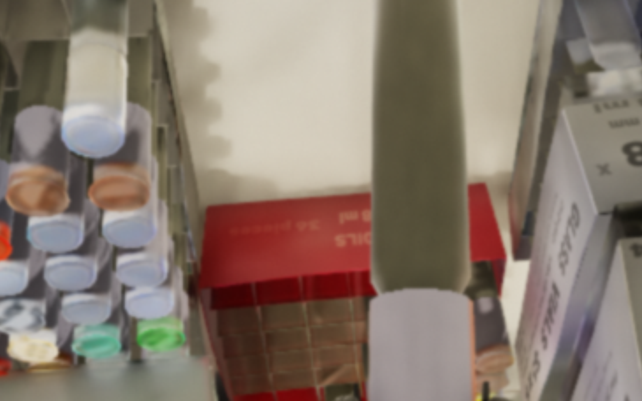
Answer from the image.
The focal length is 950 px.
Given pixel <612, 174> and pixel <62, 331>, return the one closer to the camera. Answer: pixel <612, 174>
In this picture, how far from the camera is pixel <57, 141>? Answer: 0.260 metres
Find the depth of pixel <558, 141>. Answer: 0.257 metres
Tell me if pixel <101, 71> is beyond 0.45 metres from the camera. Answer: no
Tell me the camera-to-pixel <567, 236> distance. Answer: 0.252 metres
